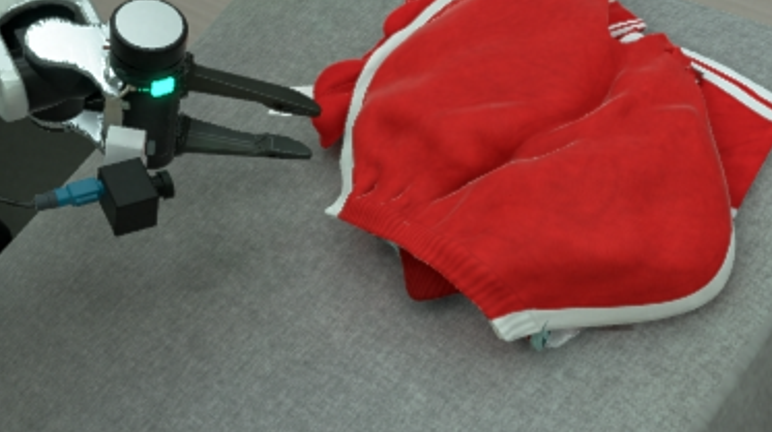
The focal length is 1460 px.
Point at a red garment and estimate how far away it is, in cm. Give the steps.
Pixel: (582, 213)
Edge pixels: (335, 201), (707, 118)
Apparent size = √((707 - 335)² + (201 - 118)²) = 381 px
Actual size ≈ 22.8 cm
Distance = focal length · actual size / apparent size = 1460 · 22.8 / 381 = 87.4 cm
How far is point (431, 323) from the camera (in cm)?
87.7
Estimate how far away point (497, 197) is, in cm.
83.2
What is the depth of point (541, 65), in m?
0.889
